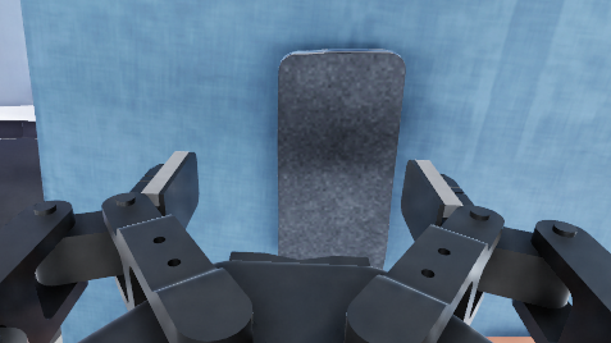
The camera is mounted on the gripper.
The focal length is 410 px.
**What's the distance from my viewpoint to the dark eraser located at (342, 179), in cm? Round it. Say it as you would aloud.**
Nineteen centimetres.

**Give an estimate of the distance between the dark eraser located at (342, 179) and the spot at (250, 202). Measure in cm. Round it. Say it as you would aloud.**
Six centimetres.

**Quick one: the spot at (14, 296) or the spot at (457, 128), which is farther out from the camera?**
The spot at (457, 128).

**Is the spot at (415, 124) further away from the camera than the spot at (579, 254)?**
Yes.

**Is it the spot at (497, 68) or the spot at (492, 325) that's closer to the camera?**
The spot at (497, 68).

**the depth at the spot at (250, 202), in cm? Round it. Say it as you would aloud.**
Twenty-two centimetres.

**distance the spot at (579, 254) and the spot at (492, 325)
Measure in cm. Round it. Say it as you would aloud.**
Seventeen centimetres.

